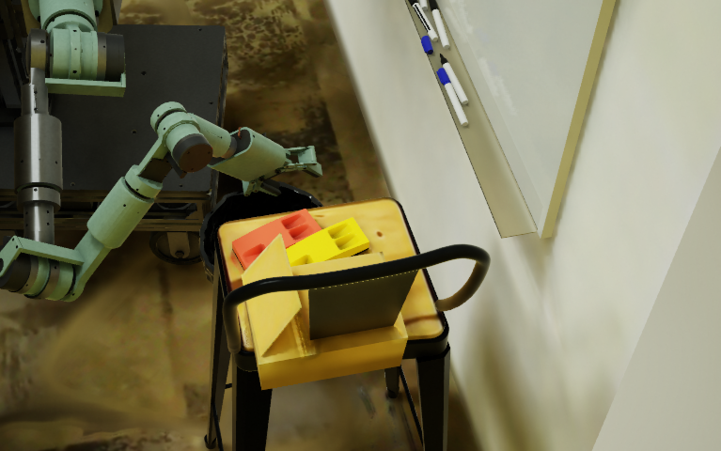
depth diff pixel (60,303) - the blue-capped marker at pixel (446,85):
0.68 metres.
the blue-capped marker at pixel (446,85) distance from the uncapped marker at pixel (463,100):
0.05 metres.
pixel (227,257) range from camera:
1.74 metres.
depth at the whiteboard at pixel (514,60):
1.68 metres.
